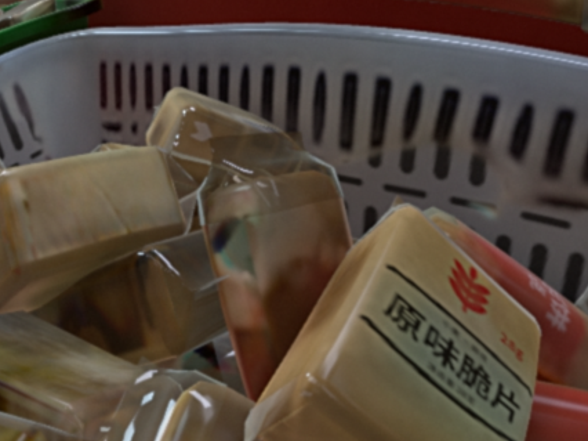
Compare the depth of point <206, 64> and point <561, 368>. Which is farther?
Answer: point <206, 64>
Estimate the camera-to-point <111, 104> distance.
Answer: 346mm
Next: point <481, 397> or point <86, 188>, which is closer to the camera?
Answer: point <481, 397>
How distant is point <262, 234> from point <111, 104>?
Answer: 242mm
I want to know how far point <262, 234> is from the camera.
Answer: 143mm
